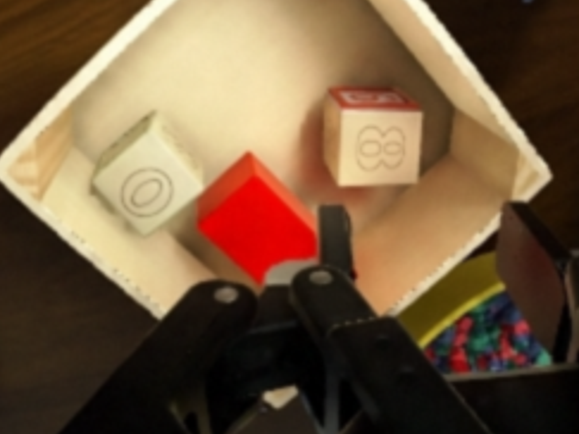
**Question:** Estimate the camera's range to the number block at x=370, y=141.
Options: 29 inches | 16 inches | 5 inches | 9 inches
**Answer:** 9 inches

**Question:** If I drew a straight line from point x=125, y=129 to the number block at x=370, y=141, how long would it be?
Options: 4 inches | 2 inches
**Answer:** 4 inches

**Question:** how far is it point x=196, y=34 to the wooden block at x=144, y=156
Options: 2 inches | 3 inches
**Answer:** 2 inches

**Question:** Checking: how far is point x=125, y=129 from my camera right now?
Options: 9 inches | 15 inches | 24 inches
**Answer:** 9 inches

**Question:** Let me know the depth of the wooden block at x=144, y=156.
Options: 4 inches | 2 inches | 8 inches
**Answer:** 8 inches

